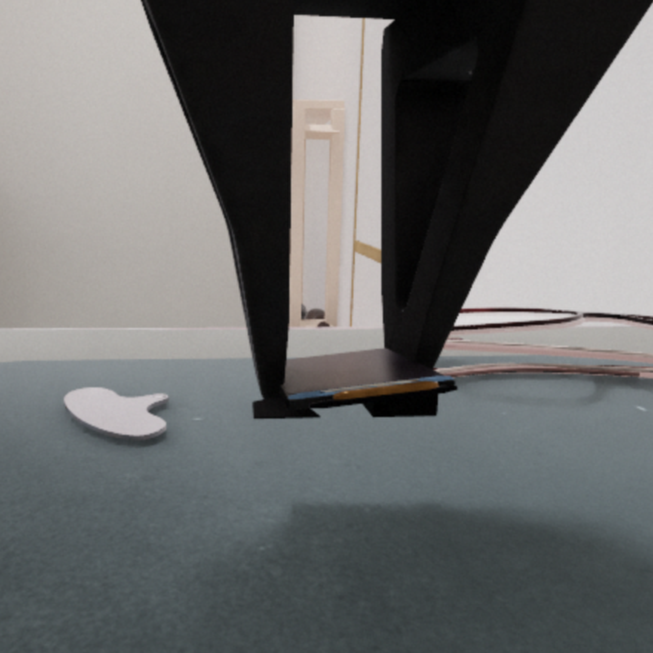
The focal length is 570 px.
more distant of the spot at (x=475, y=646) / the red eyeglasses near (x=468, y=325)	red eyeglasses near (x=468, y=325)
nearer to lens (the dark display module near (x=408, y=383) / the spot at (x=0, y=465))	dark display module near (x=408, y=383)
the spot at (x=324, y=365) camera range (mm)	111
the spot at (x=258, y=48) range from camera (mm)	69
